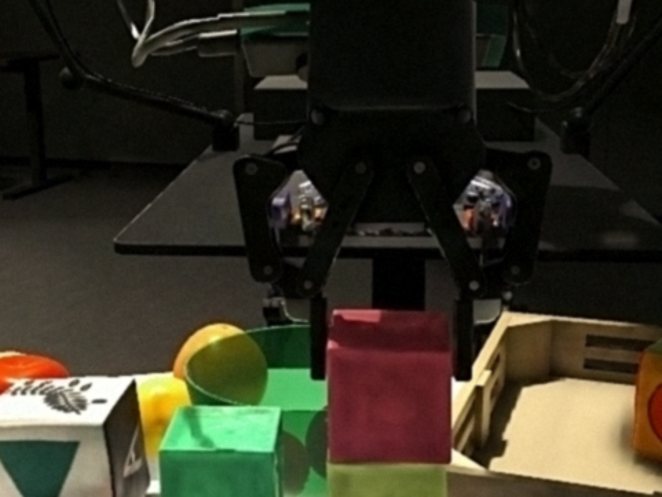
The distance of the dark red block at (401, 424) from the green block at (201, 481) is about 98 millimetres.
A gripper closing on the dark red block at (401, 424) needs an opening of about 53 millimetres.
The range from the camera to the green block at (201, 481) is 484 millimetres.
